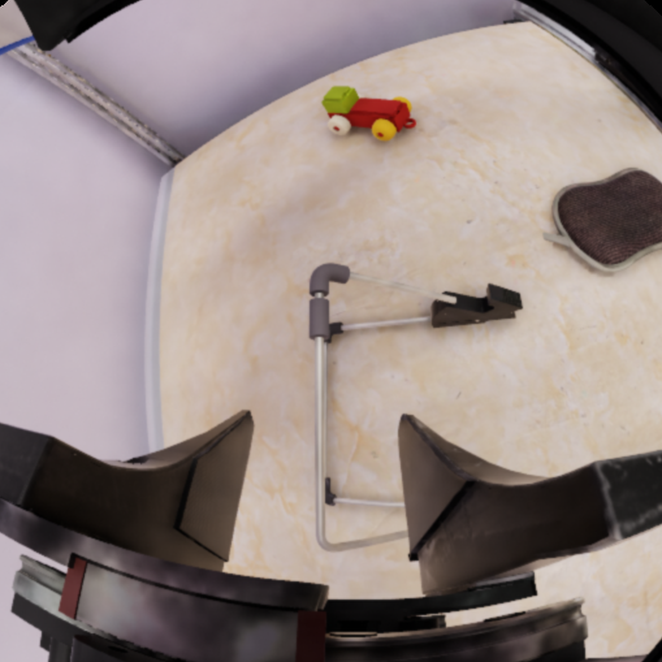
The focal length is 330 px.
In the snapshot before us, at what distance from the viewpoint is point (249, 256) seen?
379mm

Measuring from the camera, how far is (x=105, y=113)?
417 millimetres

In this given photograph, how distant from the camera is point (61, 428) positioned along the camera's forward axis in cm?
26.9

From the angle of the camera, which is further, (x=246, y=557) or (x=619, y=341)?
(x=246, y=557)

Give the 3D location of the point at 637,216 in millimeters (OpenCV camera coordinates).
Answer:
(270, -110, 193)

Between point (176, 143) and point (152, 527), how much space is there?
2.363 feet

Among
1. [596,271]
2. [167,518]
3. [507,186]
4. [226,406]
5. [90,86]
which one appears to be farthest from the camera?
[90,86]

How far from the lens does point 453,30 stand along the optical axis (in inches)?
15.92

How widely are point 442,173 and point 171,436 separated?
429 millimetres

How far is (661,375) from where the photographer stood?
174mm

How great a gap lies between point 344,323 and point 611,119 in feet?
1.347

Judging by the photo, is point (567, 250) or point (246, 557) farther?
point (246, 557)

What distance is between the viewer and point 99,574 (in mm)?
23

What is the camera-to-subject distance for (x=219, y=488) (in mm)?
99

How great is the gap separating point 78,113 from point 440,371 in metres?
0.676

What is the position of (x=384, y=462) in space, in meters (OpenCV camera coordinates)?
(0.044, 0.107, 0.254)

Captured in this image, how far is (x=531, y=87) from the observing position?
0.942 ft
